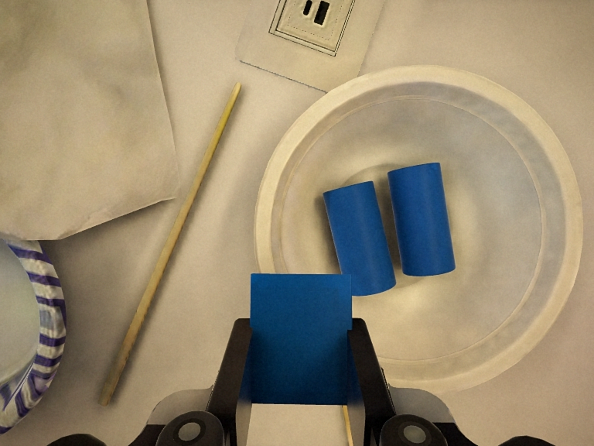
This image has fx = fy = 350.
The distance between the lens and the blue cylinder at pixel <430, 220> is 7.3 in.
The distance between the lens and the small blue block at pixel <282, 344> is 3.9 in.
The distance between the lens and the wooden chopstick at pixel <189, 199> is 8.5 in.
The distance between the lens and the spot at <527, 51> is 8.7 in.
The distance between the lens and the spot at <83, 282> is 8.7 in.
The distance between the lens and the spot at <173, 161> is 8.6 in.
